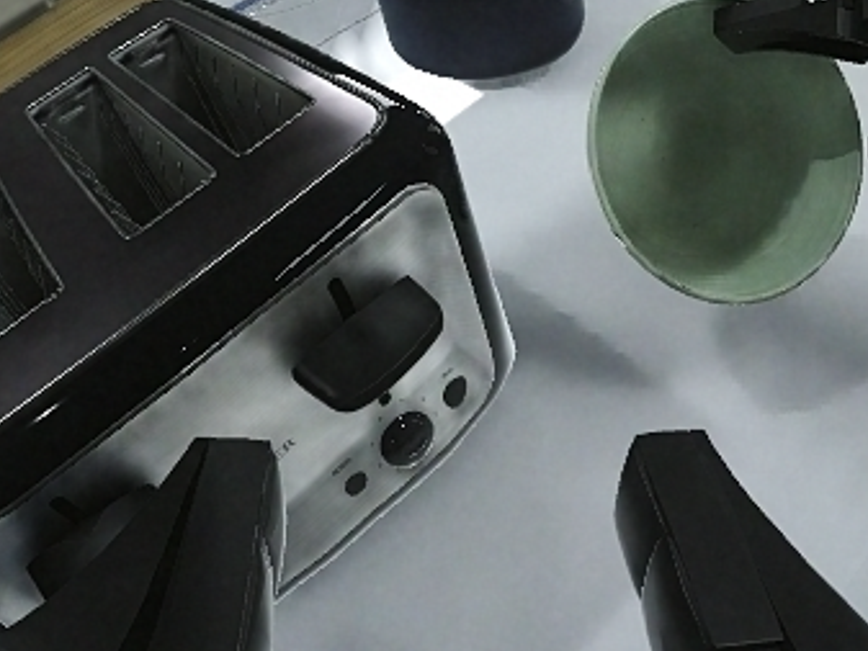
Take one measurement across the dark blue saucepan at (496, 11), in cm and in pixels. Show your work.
True size ≈ 14.9 cm
Opposite edges: (381, 15), (584, 8)
Apparent size = √((584 - 381)² + (15 - 8)²) = 203 px
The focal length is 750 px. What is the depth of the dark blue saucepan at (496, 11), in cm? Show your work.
Depth = focal length × true size / apparent size = 750 × 14.9 / 203 = 55.0 cm
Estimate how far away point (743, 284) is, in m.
0.304
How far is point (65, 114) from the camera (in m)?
0.337
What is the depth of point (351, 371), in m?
0.243
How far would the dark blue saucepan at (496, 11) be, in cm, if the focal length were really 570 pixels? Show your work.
Depth = focal length × true size / apparent size = 570 × 14.9 / 203 = 41.8 cm
